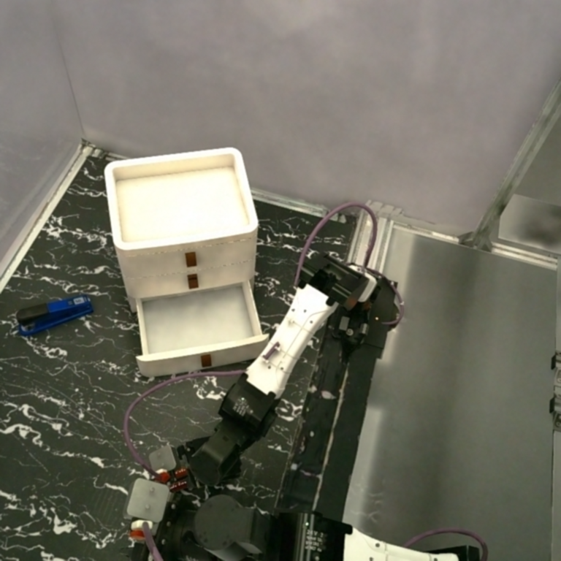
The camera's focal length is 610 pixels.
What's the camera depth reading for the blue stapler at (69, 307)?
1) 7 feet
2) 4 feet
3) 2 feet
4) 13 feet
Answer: 2
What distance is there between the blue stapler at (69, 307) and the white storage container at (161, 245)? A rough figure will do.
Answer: 1 foot
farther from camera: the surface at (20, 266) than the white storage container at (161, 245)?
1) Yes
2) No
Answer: 1
